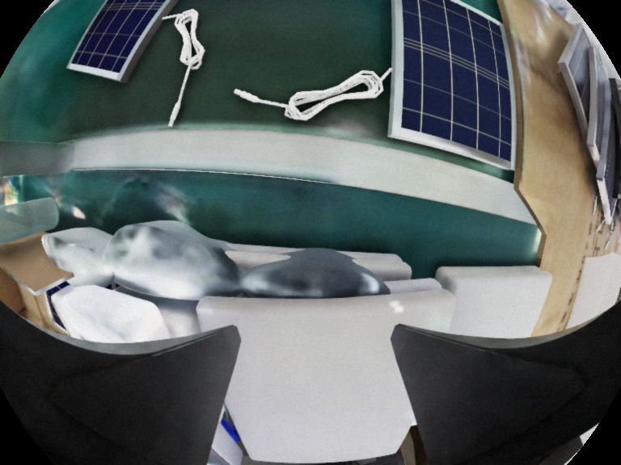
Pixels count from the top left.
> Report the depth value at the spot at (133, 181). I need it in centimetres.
Approximately 20.5 cm.
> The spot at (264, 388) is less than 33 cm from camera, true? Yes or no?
Yes.
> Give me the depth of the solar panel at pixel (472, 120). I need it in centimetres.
Approximately 19.4 cm.
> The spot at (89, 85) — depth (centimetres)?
Approximately 18.3 cm.
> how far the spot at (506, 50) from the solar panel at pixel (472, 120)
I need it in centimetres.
Approximately 14.5 cm.
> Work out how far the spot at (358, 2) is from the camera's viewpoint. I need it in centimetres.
Approximately 17.4 cm.
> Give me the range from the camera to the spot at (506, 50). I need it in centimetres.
Approximately 16.7 cm.
